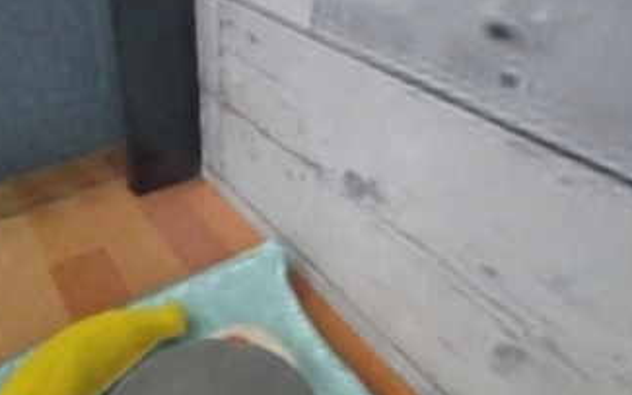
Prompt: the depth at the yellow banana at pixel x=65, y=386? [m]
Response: 0.134 m.

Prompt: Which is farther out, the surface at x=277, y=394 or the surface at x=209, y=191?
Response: The surface at x=209, y=191.

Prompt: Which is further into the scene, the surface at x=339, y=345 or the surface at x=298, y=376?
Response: The surface at x=339, y=345.

